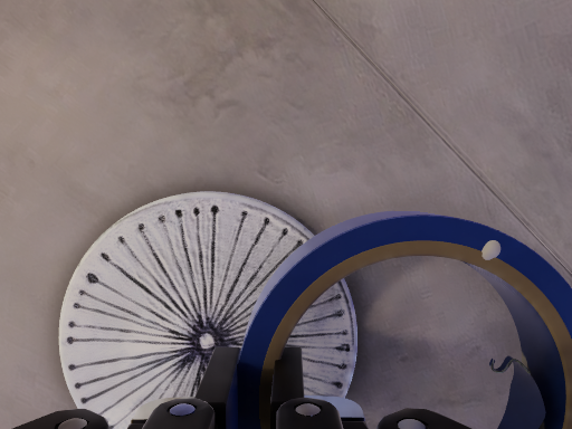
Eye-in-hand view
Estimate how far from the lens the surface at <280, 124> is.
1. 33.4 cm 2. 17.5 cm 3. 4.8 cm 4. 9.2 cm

2.

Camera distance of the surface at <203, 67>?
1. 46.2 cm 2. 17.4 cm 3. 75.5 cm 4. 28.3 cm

2.

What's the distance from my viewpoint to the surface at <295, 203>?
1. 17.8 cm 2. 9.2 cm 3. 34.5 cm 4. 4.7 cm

1.

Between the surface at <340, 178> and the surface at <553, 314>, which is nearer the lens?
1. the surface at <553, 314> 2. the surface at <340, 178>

1.

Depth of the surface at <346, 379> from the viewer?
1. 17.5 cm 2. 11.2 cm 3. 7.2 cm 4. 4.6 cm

1.

